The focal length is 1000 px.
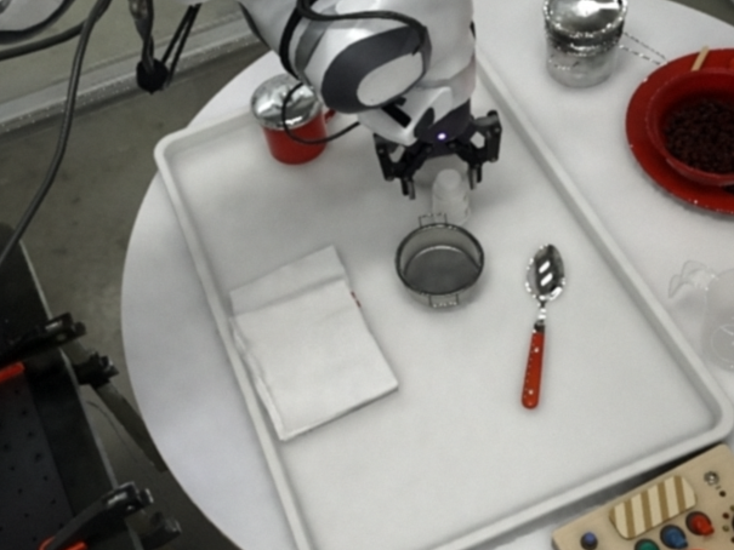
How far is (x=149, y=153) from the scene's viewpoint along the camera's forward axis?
7.591 feet

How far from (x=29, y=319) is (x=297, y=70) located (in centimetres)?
38.6

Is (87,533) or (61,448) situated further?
(61,448)

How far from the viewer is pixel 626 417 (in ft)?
3.43

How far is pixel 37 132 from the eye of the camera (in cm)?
239.4

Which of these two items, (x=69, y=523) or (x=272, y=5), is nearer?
(x=69, y=523)

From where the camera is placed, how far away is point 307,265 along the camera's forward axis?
118.3 centimetres

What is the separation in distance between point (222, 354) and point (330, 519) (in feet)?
0.77

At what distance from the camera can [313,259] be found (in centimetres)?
118.5

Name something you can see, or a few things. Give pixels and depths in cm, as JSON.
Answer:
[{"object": "white folded cloth", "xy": [309, 314], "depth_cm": 112.6}, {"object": "round metal container", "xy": [443, 273], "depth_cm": 116.0}]

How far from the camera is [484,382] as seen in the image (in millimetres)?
1082

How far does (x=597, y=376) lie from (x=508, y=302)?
127 millimetres

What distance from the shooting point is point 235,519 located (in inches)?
40.78

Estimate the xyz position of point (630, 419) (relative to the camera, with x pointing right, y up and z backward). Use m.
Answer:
(0.267, -0.147, -1.043)

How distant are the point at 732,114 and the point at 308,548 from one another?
700 mm

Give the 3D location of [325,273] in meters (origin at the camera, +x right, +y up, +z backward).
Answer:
(-0.049, 0.002, -1.173)

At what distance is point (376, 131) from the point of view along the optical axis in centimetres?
97.8

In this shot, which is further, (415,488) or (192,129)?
(192,129)
